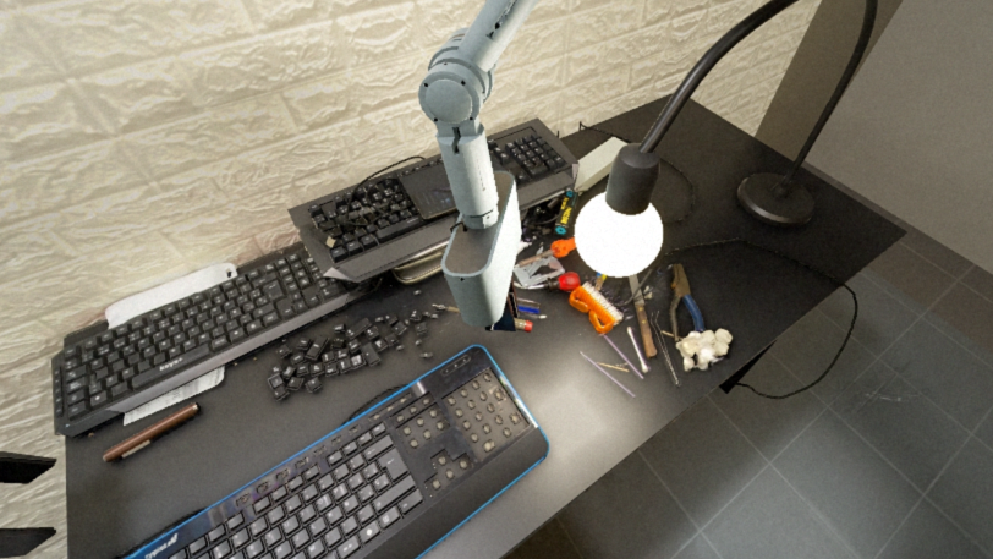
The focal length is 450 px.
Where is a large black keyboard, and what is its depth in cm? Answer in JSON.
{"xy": [400, 236], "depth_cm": 69.8}
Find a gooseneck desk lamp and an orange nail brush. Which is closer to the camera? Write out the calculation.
Gooseneck desk lamp: at (604, 237), depth ≈ 41.8 cm
Orange nail brush: at (609, 317), depth ≈ 68.0 cm
Depths: 41.8 < 68.0
Closer to the camera: gooseneck desk lamp
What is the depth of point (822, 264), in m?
0.787
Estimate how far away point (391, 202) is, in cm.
72.8
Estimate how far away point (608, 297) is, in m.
0.730
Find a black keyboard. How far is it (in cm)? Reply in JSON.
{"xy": [457, 451], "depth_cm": 55.3}
